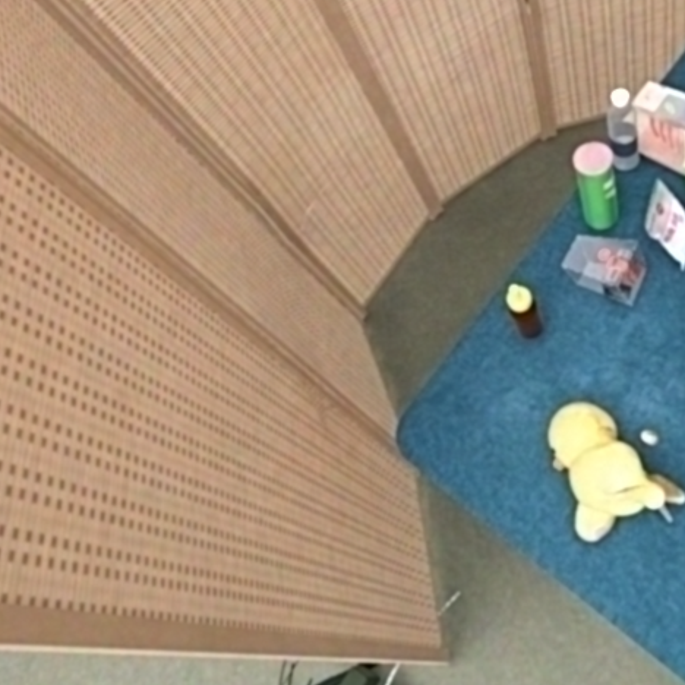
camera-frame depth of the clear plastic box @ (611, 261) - 1.23 m
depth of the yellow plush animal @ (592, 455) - 1.10 m
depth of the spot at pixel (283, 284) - 1.69 m
